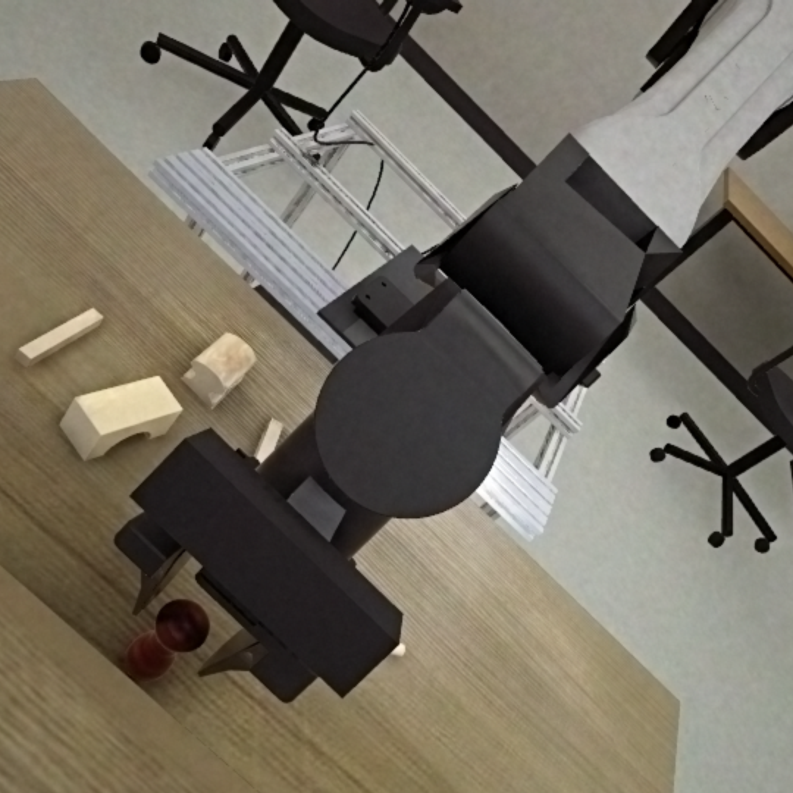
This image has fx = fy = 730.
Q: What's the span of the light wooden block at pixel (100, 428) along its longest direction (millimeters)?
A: 67 mm
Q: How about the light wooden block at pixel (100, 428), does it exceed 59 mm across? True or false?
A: False
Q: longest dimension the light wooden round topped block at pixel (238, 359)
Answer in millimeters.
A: 53 mm
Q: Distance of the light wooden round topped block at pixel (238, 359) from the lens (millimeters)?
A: 537 mm
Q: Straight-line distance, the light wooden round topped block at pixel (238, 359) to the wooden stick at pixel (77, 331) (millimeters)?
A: 108 mm
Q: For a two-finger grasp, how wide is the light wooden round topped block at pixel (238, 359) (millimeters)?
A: 34 mm
